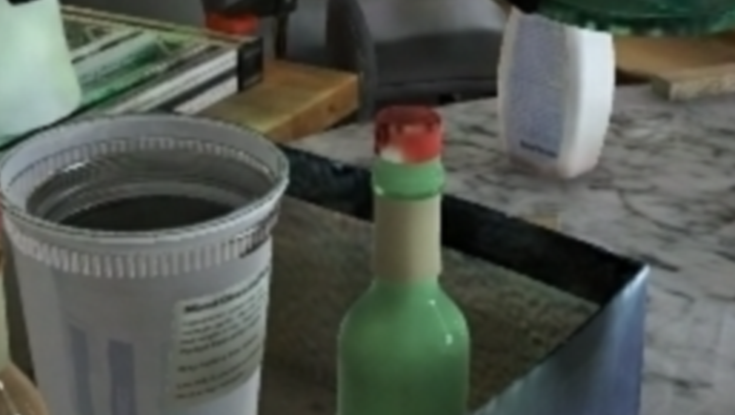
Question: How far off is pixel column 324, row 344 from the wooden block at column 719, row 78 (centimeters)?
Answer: 51.2 centimetres.

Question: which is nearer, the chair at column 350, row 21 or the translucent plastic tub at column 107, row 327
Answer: The translucent plastic tub.

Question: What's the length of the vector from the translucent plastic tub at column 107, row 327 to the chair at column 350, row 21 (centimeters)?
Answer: 88.3 centimetres.

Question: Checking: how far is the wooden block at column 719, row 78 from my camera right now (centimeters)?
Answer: 104.2 centimetres.

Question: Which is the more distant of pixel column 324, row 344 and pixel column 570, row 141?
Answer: Pixel column 570, row 141.

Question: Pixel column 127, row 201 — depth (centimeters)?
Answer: 58.6 centimetres.

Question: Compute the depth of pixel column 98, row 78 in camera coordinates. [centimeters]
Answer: 108.2 centimetres.

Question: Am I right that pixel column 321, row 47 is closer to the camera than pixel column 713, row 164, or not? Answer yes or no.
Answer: No.

